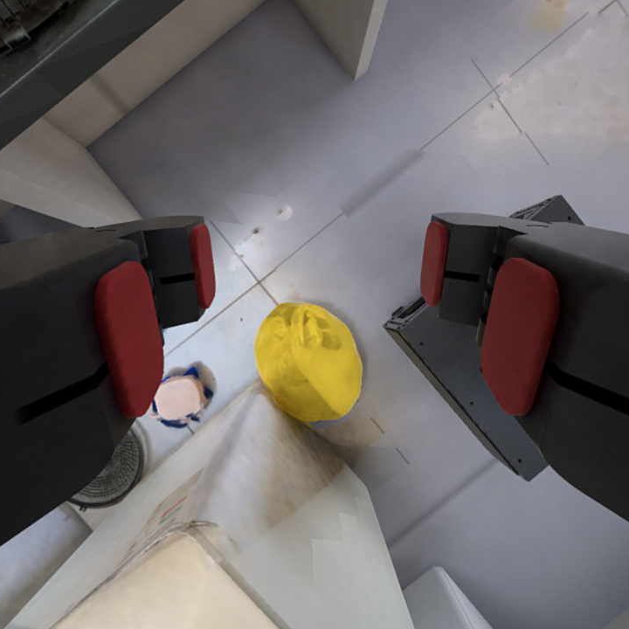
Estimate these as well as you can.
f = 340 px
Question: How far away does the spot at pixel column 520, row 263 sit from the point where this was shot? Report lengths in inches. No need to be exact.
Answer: 3in from the camera.

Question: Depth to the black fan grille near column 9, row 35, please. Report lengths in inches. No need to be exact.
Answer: Maybe 11in.

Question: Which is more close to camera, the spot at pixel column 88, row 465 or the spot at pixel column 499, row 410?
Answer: The spot at pixel column 88, row 465.

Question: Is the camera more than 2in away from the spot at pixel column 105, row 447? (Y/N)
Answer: Y

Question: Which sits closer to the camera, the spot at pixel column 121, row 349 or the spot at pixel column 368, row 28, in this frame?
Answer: The closer one is the spot at pixel column 121, row 349.

